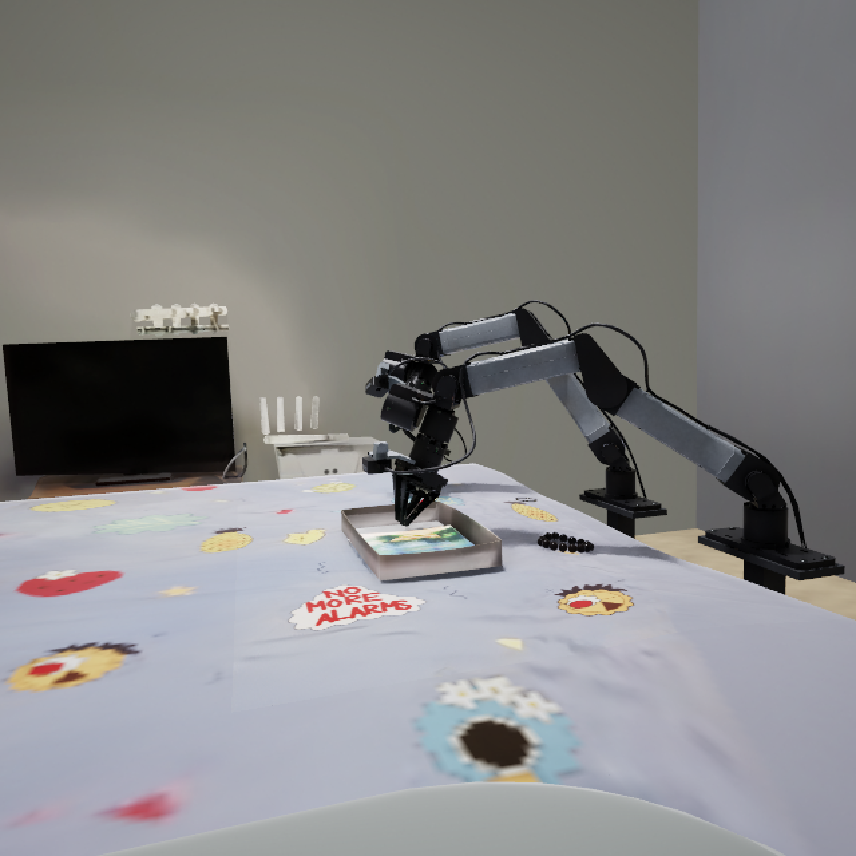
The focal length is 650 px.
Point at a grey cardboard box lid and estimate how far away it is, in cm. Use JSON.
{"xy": [365, 516], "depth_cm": 117.8}
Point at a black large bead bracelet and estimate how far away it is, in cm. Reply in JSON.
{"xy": [549, 545], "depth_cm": 102.0}
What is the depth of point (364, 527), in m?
1.18
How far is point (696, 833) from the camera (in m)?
0.19
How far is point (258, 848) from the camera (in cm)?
18.2
